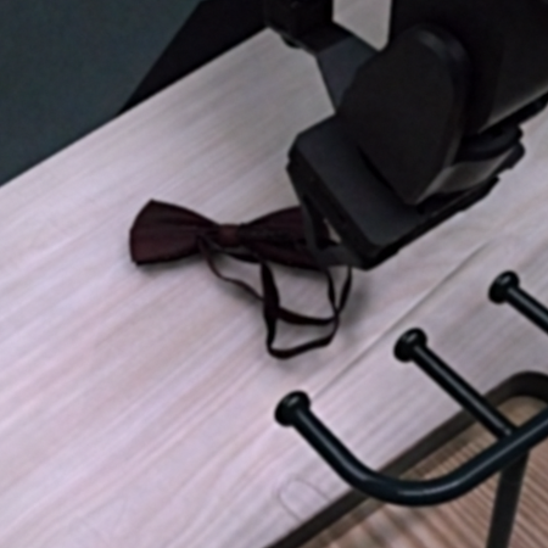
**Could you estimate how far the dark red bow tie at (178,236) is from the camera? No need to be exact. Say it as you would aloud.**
sixty-four centimetres

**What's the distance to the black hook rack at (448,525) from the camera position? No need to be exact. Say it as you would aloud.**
fifty-one centimetres

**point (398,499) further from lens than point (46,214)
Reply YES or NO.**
NO

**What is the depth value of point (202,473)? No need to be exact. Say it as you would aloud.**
fifty-four centimetres

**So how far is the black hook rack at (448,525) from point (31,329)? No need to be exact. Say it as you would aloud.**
twenty-six centimetres

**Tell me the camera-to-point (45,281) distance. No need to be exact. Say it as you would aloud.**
sixty-three centimetres

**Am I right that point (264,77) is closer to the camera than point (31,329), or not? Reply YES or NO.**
NO

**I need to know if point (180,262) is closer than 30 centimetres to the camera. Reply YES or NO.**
NO

